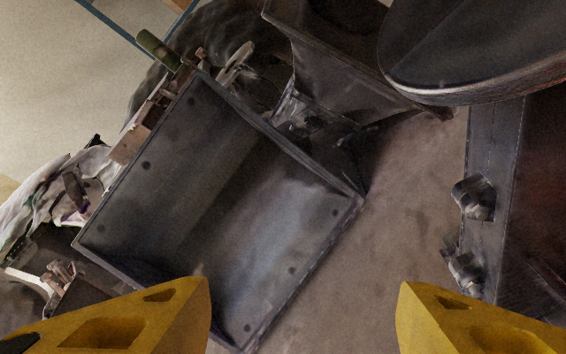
- the point at <244, 109> lateral offset from jaws: left: 60 mm
- TCP lateral offset to the point at <384, 98>: right: 90 mm
- side shift to align with the point at <150, 236>: left: 177 mm
- the point at <244, 109> depth along approach from the gripper tips: 346 mm
